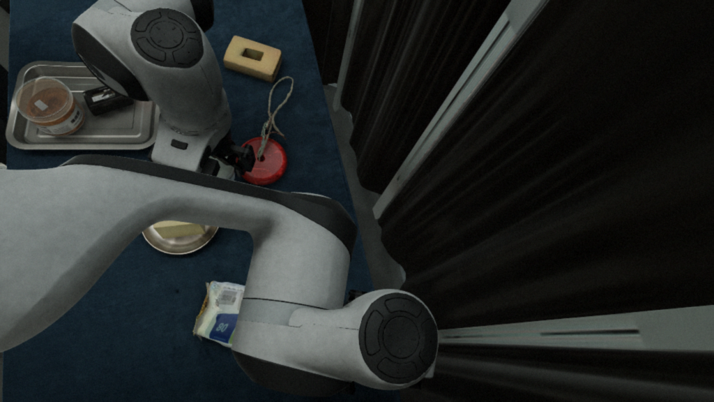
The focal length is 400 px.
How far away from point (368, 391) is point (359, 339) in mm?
437

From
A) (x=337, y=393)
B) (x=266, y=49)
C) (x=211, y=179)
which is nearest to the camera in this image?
(x=211, y=179)

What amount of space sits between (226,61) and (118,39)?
0.407 meters

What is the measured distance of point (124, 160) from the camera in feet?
0.908

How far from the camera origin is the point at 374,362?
305 mm

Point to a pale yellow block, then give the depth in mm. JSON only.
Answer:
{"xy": [268, 72], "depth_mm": 827}

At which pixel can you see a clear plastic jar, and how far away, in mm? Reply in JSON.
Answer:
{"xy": [70, 126], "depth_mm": 728}

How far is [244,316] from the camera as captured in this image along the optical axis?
1.148 ft

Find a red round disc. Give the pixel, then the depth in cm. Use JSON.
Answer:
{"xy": [259, 175], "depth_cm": 76.8}

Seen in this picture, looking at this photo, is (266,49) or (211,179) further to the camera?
(266,49)

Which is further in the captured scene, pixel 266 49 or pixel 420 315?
pixel 266 49

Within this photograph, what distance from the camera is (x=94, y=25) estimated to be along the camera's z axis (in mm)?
443

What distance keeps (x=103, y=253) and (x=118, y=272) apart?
0.505 metres

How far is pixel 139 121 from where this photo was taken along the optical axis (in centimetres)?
77.5

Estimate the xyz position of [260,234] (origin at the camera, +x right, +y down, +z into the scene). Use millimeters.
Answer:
(-89, 31, 372)

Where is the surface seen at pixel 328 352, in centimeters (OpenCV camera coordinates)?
(-2.2, 12.1, 31.9)

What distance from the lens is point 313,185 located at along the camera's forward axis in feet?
2.607

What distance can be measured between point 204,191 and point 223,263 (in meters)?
0.440

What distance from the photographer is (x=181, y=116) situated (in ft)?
1.624

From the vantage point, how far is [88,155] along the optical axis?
0.271 metres
